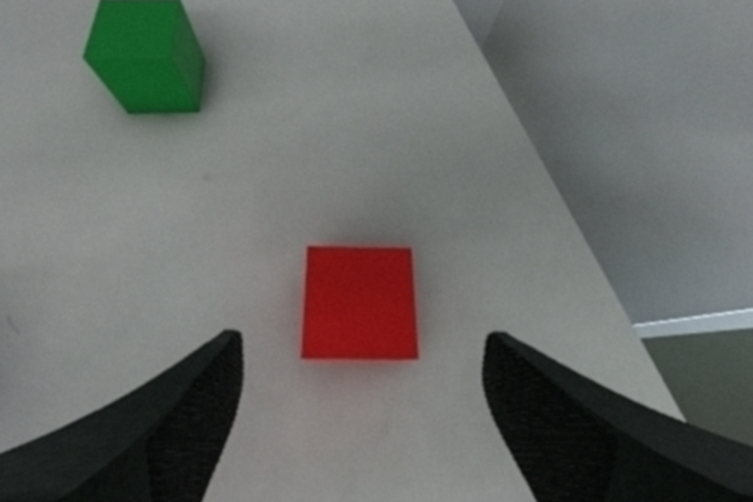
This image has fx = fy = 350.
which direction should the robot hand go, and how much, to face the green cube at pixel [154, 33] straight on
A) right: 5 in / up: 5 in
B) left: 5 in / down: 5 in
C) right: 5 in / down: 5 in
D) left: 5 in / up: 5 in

D

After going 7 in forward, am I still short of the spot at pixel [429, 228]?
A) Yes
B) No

B

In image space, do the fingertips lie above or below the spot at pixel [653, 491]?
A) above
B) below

A

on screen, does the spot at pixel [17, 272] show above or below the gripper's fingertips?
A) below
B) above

B

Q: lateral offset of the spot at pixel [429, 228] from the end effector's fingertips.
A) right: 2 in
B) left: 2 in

A

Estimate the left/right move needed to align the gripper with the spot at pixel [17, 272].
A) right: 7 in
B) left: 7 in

B

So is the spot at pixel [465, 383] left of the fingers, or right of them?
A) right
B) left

A

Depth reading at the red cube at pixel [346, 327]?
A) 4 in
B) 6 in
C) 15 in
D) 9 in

B

